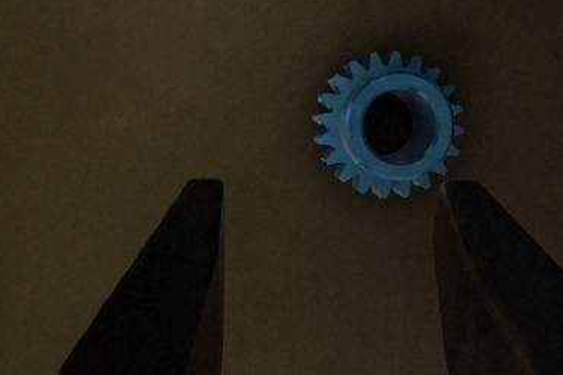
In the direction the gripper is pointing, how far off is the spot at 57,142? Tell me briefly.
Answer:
3.7 centimeters more.
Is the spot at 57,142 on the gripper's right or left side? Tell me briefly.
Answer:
I'm going with left.
